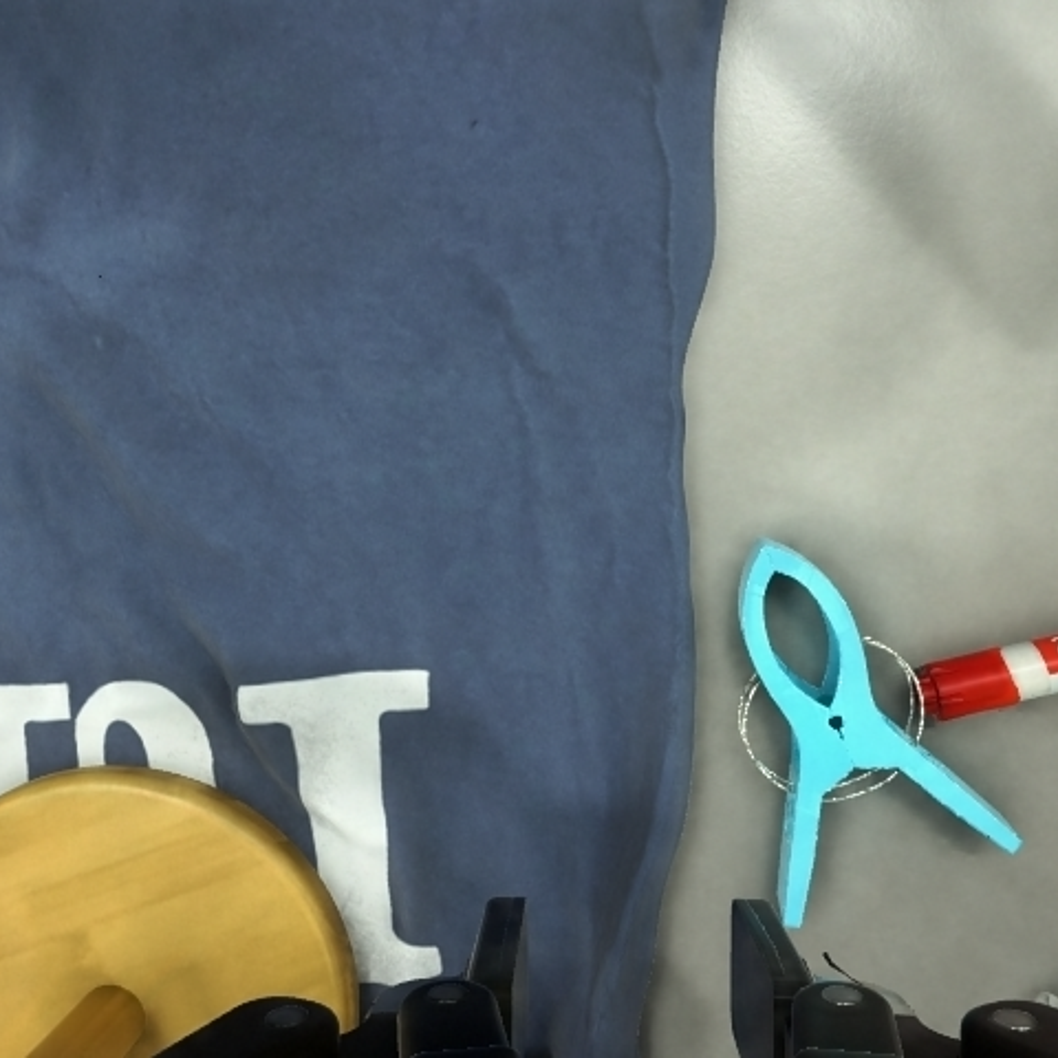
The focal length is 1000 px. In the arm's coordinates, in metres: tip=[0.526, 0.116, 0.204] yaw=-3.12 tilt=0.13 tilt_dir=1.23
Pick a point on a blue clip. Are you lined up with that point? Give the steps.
Blue clip: pixel (823, 743)
Where the gripper would land: (631, 698)
Gap right in the image: about 0.059 m
Gap up in the image: about -0.008 m
Image right, in the arm's axes = (cos(yaw), sin(yaw)) = (cos(-3.12), sin(-3.12)) = (-1.000, -0.022)
Image up, in the arm's axes = (-sin(yaw), cos(yaw)) = (0.022, -1.000)
Move = gap right * image right + gap up * image up = 0.059 * (-1.000, -0.022) + (-0.008) * (0.022, -1.000) = (-0.059, 0.007) m
Target = tip + move = (0.526, 0.116) + (-0.059, 0.007) = (0.467, 0.123) m
Length of the move = sqrt((-0.059)^2 + 0.007^2) = 0.059 m
Lined up (within 0.02 m)? 0.059 >= 0.02, so no
